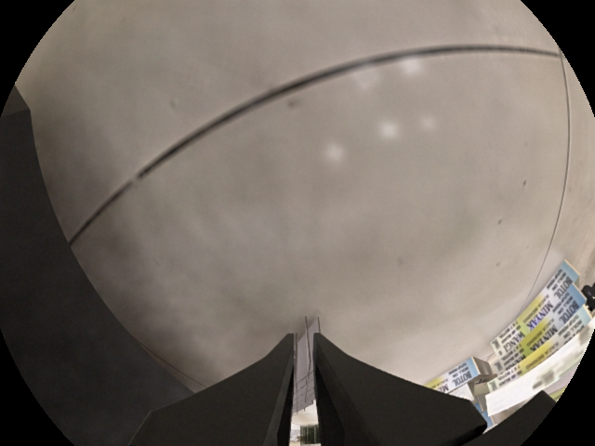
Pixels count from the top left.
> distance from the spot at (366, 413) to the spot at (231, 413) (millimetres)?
22
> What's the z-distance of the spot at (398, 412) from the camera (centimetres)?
2.3
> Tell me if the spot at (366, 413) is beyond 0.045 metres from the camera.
nope
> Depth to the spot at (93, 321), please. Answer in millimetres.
51
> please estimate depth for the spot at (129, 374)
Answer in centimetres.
6.1
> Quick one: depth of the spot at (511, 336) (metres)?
0.147
